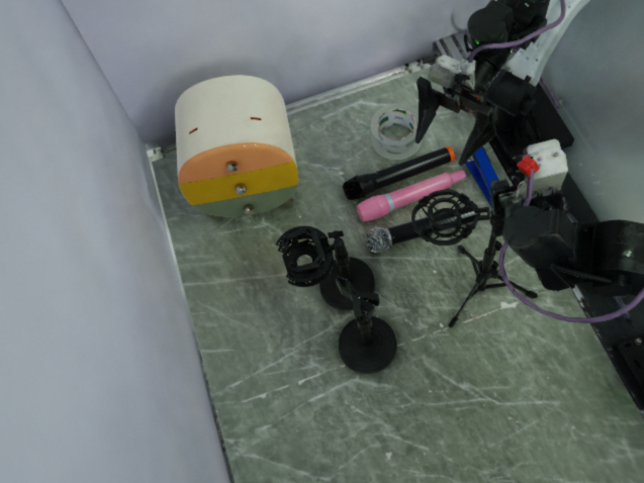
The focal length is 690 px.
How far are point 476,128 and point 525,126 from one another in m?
0.381

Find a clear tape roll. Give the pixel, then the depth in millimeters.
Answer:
(377,125), 1473 millimeters

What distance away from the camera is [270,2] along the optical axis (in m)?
1.378

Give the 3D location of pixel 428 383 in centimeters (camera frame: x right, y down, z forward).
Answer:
(19.3, 25.9, 126.4)

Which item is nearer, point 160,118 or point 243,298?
point 243,298

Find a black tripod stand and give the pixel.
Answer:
(423, 234)

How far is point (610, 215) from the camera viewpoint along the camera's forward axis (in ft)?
4.517

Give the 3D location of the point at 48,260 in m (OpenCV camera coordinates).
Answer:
(-0.274, 0.019, 0.692)

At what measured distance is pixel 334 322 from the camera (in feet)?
4.387

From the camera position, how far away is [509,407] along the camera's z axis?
1.229 m

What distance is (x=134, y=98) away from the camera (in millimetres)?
1476

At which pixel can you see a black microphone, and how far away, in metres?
(428, 162), 1.441 metres

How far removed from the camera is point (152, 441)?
0.856 meters

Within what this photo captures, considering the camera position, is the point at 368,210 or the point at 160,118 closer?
the point at 368,210

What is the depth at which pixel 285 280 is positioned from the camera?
54.70 inches

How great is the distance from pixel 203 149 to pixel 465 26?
0.743 meters

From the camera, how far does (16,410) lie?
20.69 inches

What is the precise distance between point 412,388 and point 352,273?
0.251 metres

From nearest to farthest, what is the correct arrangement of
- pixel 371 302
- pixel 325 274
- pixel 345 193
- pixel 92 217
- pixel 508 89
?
pixel 92 217 → pixel 371 302 → pixel 325 274 → pixel 508 89 → pixel 345 193

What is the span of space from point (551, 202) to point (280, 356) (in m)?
0.616

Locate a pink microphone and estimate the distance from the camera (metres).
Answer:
(383,206), 1.398 metres
